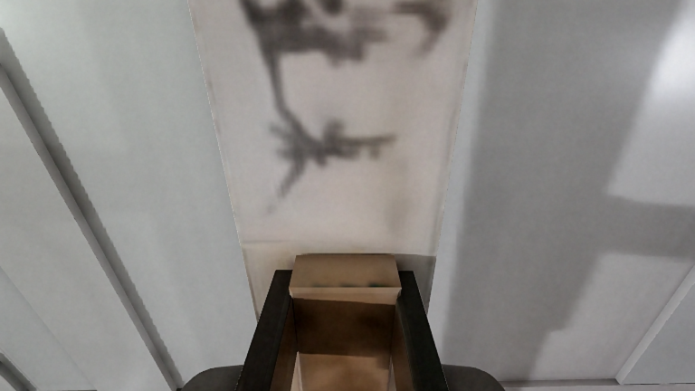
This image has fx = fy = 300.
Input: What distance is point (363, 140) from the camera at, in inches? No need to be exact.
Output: 3 in
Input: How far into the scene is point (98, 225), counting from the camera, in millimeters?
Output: 155 mm
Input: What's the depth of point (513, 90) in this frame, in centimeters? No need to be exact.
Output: 12 cm
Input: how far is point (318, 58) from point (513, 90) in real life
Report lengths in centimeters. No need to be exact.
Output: 10 cm
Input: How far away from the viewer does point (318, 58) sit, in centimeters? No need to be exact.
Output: 7 cm
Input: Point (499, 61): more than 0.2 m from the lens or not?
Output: no
